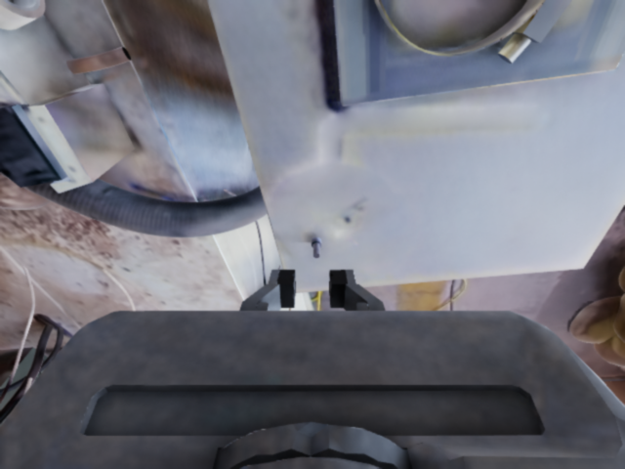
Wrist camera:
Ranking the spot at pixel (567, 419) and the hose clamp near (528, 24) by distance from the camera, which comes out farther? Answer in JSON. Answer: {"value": "hose clamp near (528, 24)"}
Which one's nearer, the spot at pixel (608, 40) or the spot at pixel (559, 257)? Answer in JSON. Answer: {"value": "spot at pixel (608, 40)"}
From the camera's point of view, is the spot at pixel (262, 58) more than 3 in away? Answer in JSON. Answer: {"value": true}
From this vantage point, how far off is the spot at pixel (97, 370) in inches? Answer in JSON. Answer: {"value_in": 4}
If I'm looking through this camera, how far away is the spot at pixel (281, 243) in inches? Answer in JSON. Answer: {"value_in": 9}
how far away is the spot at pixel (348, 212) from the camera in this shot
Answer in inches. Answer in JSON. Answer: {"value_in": 8}
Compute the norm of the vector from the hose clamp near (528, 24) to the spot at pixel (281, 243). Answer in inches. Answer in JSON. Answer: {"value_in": 7}
